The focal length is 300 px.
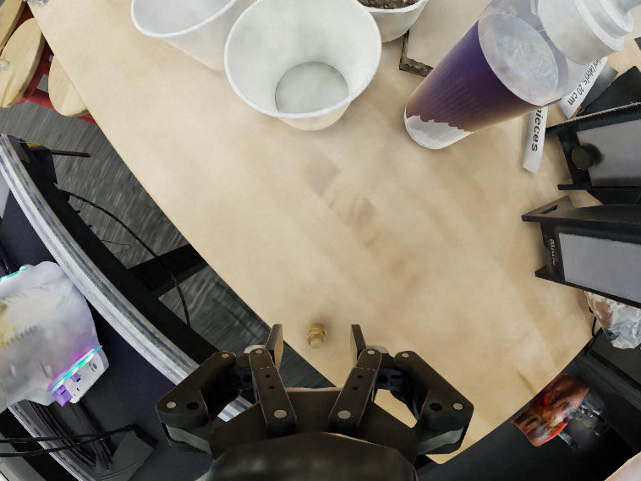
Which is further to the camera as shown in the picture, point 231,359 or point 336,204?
point 336,204

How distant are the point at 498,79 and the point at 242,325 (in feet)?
4.469

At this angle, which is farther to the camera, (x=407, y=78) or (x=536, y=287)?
(x=536, y=287)

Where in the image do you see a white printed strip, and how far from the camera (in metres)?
(534, 158), 0.196 metres

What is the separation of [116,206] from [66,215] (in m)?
1.148

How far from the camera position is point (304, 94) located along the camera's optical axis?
8.05 inches

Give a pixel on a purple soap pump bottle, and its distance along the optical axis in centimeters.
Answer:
[453,99], 12.1 centimeters

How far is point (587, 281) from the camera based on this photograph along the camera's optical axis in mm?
156

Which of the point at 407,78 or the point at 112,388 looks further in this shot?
the point at 112,388

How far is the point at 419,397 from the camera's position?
12.7 cm

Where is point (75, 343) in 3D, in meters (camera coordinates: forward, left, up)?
(0.232, 0.267, -0.113)

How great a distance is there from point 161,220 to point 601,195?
4.718ft

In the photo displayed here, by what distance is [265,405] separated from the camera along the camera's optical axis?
4.14 inches

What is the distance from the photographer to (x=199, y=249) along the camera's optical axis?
23.4 centimetres

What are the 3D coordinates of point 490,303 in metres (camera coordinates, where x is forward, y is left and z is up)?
(0.233, -0.153, -0.057)

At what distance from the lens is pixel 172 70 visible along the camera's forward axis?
0.681ft

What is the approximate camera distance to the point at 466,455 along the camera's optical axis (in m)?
0.668

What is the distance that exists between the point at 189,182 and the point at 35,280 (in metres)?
0.225

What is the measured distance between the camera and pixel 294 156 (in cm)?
21.9

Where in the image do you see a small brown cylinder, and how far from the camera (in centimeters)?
[317,339], 21.9 centimeters
